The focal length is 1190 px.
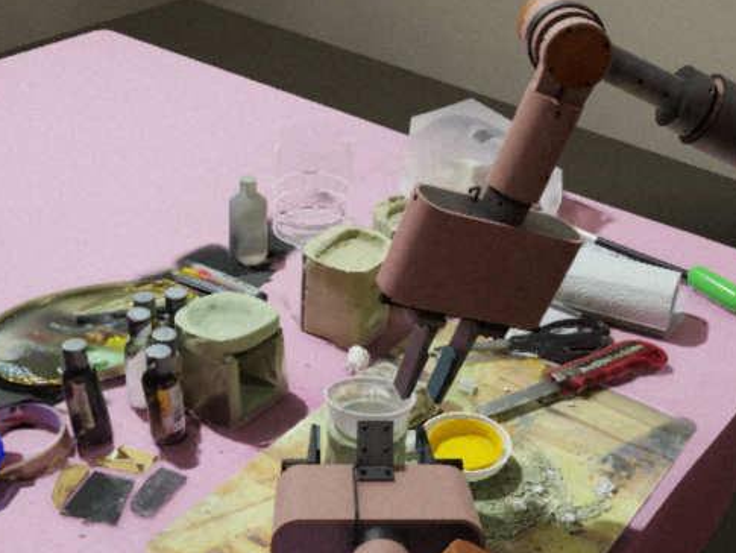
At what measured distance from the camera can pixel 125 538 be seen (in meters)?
0.963

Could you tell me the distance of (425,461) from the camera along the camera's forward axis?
931 millimetres

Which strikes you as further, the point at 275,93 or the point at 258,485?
the point at 275,93

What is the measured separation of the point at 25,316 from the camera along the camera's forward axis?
121.0 centimetres

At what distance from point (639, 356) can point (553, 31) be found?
0.450 m

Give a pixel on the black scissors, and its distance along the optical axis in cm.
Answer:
(536, 341), 120.7 cm

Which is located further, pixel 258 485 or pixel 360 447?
pixel 258 485

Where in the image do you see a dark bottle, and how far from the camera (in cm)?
[94, 407], 104.8 cm

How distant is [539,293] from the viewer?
926mm

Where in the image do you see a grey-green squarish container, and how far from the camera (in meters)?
(237, 339), 1.057 meters

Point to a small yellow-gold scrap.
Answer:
(126, 461)

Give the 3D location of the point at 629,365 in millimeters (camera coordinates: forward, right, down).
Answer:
(1180, 259, 88)

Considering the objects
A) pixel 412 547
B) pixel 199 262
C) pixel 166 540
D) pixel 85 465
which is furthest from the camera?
pixel 199 262

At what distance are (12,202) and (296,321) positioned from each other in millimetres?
415

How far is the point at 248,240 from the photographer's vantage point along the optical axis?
1.317m

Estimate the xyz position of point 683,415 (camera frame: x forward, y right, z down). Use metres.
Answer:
(1.136, 0.302, 0.133)

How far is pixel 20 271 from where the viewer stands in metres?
1.298

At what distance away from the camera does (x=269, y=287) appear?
129.5 cm

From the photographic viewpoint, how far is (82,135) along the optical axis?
159.6cm

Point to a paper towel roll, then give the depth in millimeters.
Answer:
[625, 281], 1239 millimeters

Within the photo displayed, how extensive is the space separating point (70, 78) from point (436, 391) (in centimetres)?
101.0

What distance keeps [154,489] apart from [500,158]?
404mm
